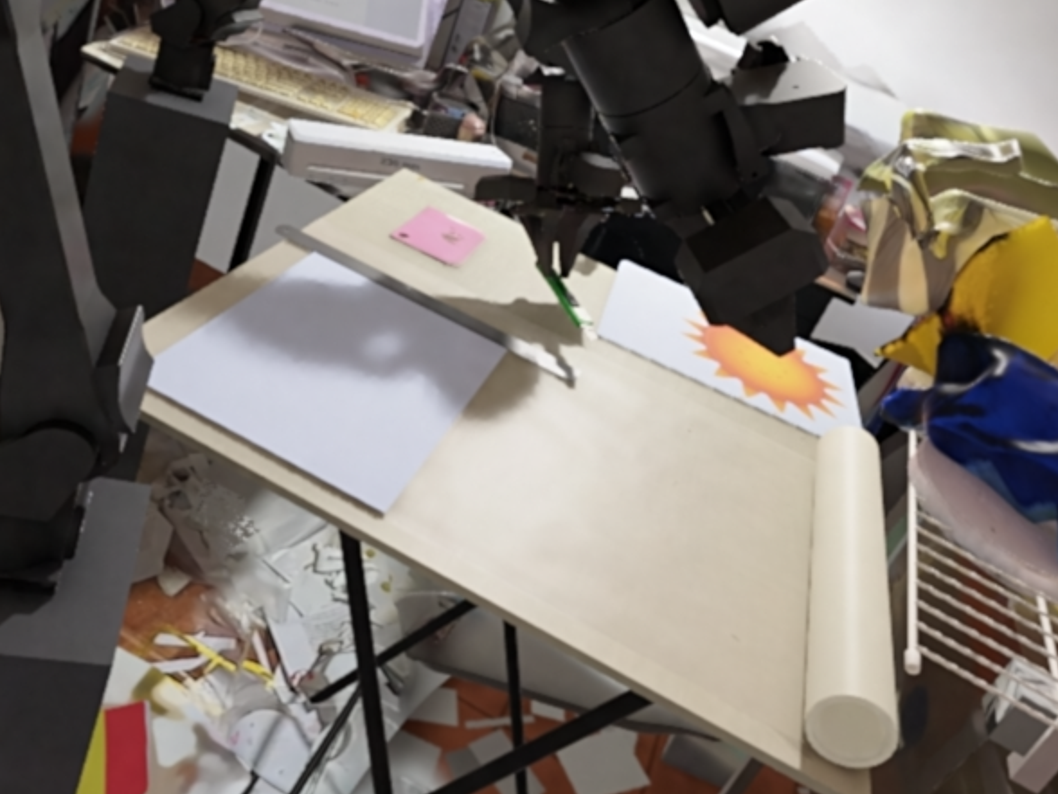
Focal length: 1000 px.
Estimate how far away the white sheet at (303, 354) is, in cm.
85.3
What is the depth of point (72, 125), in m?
1.915
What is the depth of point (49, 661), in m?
0.520
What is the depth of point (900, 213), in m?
1.204
